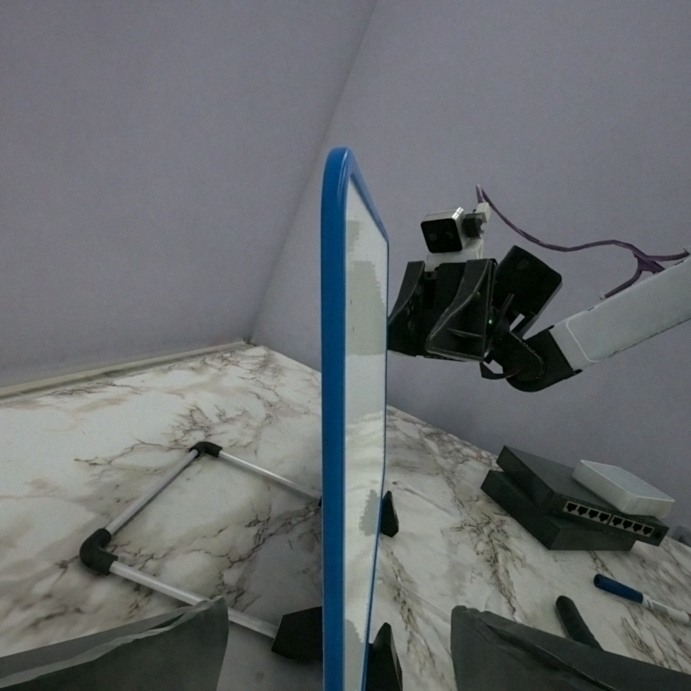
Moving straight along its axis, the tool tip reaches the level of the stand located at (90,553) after 106 mm.
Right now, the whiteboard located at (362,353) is 90 mm from the gripper tips.
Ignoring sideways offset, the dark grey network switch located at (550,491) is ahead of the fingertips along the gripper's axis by 312 mm.
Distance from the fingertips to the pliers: 328 mm.
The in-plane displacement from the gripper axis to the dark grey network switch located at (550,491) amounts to 207 mm to the right and 210 mm down.
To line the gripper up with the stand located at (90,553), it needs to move 125 mm to the left.
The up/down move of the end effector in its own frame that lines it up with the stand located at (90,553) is 93 mm down.
